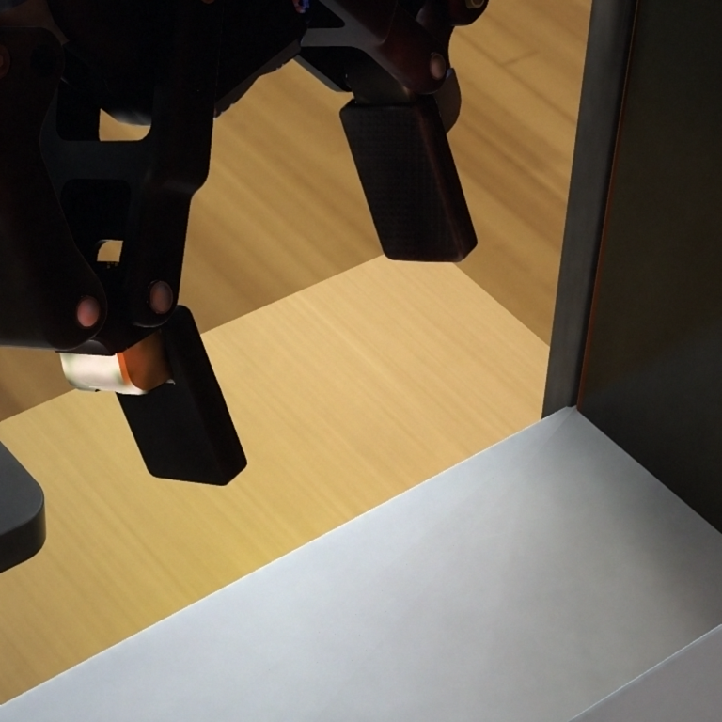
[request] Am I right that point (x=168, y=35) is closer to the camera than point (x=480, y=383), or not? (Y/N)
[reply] Y.
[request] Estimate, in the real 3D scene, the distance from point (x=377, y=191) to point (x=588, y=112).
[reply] 0.512 m.
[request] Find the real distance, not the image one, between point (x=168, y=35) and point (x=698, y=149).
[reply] 0.562 m.
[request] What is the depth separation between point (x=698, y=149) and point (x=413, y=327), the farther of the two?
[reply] 1.496 m.
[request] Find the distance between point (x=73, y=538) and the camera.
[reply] 2.182 m.
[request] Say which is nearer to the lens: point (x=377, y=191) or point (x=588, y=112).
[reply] Point (x=377, y=191).
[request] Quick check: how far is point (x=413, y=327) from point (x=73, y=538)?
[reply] 0.465 m.
